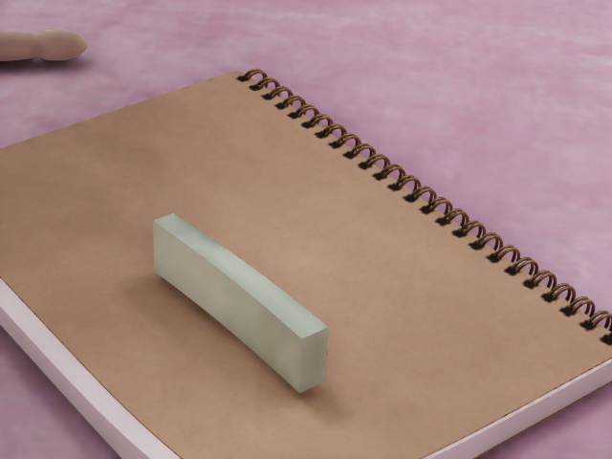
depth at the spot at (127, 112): 53.1 cm
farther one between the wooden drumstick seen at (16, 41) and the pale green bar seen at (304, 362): the wooden drumstick
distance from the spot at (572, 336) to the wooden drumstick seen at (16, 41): 26.7 cm
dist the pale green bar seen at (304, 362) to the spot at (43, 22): 27.5 cm
